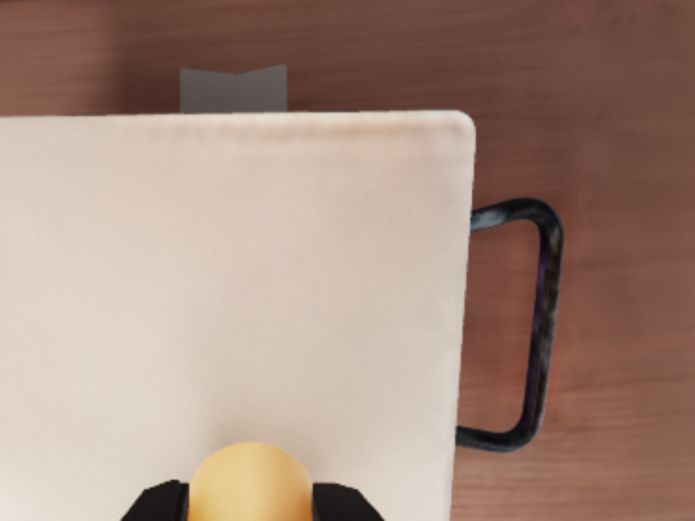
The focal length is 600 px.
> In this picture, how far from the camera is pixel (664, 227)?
27.9 cm
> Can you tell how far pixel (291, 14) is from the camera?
24.4 cm
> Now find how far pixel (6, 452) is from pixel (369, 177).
12.9 cm
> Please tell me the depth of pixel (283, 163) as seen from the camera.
15.7 cm
